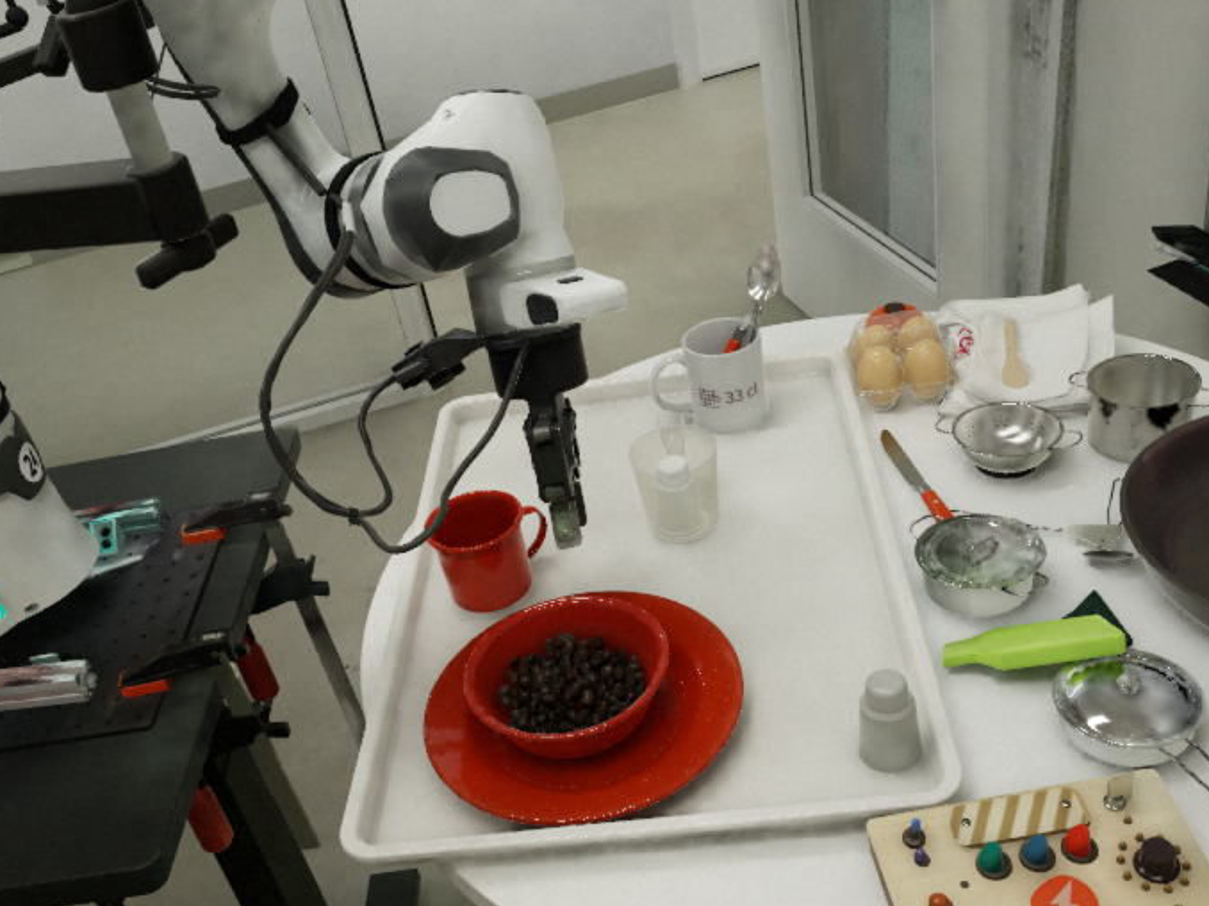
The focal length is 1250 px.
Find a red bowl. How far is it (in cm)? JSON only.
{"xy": [542, 617], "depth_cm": 104.6}
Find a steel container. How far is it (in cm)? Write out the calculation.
Location: (1163, 386)
Opposite edges: (1087, 428), (1184, 362)
Size in the image = √((1184 - 1087)² + (428 - 362)²) = 117 px
Actual size ≈ 10.3 cm
Distance = focal length × actual size / size in the image = 1250 × 10.3 / 117 = 110.0 cm
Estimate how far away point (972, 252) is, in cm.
217.0
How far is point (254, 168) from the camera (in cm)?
92.9
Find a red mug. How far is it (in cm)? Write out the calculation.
Location: (473, 551)
Opposite edges: (456, 605), (513, 497)
Size in the image = √((513 - 456)² + (605 - 497)²) = 122 px
Actual size ≈ 11.1 cm
Distance = focal length × actual size / size in the image = 1250 × 11.1 / 122 = 113.7 cm
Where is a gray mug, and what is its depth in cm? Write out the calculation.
Location: (724, 384)
Opposite edges: (649, 384), (764, 372)
Size in the image = √((764 - 649)² + (384 - 372)²) = 116 px
Actual size ≈ 12.0 cm
Distance = focal length × actual size / size in the image = 1250 × 12.0 / 116 = 129.3 cm
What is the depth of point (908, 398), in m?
1.310
